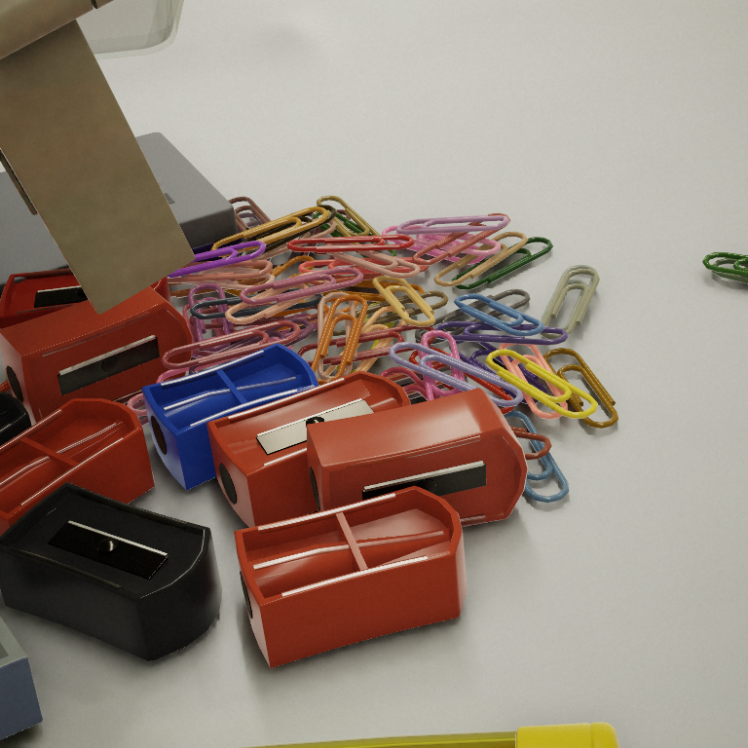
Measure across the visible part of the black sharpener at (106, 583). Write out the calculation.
Actual size ≈ 2.3 cm
Edges: (90, 635), (131, 505)
Apparent size = √((131 - 90)² + (635 - 505)²) = 136 px
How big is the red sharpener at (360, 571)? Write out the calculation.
Actual size ≈ 3.5 cm
Edges: (245, 601), (463, 546)
Apparent size = √((463 - 245)² + (601 - 546)²) = 225 px
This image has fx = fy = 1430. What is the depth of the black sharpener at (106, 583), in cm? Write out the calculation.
Depth = focal length × actual size / apparent size = 1430 × 2.3 / 136 = 24.2 cm
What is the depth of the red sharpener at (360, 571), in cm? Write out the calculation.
Depth = focal length × actual size / apparent size = 1430 × 3.5 / 225 = 22.2 cm
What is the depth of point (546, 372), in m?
0.281
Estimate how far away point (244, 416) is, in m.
0.263
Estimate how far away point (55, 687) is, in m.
0.228
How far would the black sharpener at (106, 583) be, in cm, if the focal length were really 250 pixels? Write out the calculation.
Depth = focal length × actual size / apparent size = 250 × 2.3 / 136 = 4.2 cm
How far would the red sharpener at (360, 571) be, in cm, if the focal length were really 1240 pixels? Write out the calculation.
Depth = focal length × actual size / apparent size = 1240 × 3.5 / 225 = 19.3 cm
